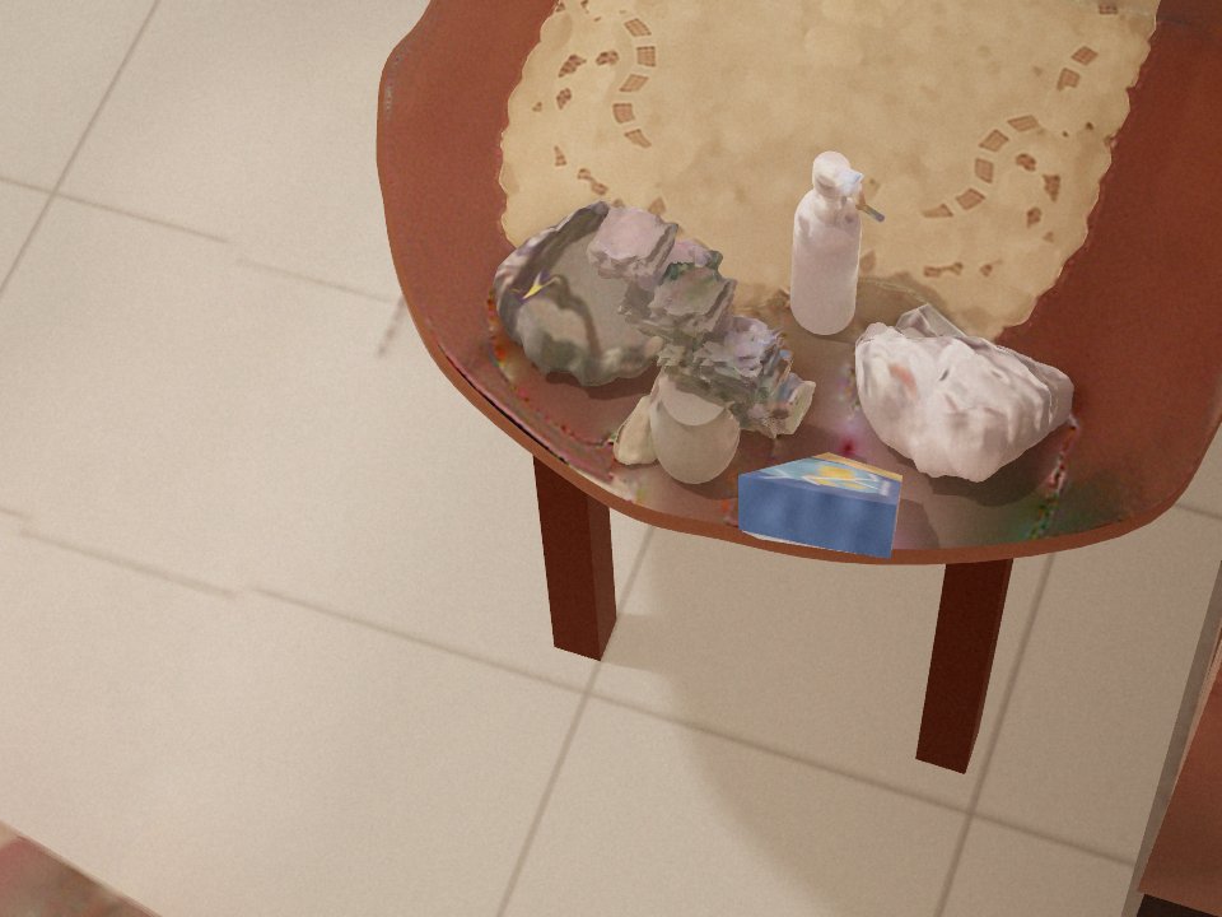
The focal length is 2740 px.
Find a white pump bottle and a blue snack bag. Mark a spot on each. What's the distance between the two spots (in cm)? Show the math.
White pump bottle: at (840, 233), depth ≈ 180.4 cm
Blue snack bag: at (780, 502), depth ≈ 171.2 cm
Offset in the image plane ≈ 18.3 cm
Depth offset = 180.4 − 171.2 = 9.2 cm
Distance = √(offset in the image plane² + depth offset²) = √(18.3² + 9.2²) = 20.5 cm
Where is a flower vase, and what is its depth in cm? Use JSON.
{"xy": [698, 408], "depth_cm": 179.5}
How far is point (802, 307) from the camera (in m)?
1.88
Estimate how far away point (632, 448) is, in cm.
185.3
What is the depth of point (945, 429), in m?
1.79
